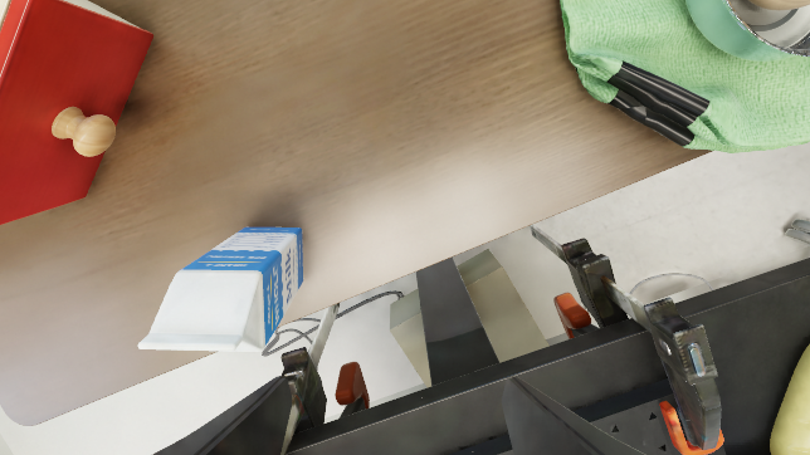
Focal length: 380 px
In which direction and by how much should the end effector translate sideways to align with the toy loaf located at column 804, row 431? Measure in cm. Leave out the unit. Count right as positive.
26.1
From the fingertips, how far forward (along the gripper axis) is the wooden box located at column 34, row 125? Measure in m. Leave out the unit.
0.105
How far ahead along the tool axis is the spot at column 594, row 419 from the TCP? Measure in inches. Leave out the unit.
3.0
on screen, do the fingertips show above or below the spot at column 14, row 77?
below
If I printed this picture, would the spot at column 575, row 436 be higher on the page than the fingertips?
no
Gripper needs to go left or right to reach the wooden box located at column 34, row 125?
left
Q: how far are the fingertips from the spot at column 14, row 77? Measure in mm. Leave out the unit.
191
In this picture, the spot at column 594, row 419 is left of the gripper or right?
right
